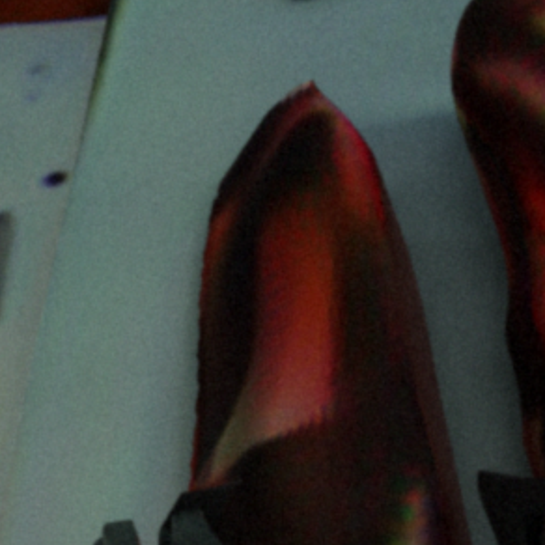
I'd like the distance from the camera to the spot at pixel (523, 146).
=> The distance between the lens and the spot at pixel (523, 146) is 274 mm.
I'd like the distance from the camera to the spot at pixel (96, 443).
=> The distance between the lens and the spot at pixel (96, 443) is 319 mm.
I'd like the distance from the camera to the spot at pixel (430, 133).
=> The distance between the lens and the spot at pixel (430, 133) is 390 mm.
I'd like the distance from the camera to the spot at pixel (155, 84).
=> The distance between the lens and the spot at pixel (155, 84) is 421 mm.
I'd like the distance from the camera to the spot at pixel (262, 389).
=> The distance between the lens and the spot at pixel (262, 389) is 267 mm.
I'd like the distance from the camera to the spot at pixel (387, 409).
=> The distance between the lens and the spot at pixel (387, 409) is 232 mm.
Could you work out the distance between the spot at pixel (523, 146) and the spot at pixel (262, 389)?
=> The 3D distance between the spot at pixel (523, 146) and the spot at pixel (262, 389) comes to 134 mm.
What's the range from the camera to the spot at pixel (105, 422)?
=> The depth of the spot at pixel (105, 422) is 323 mm.
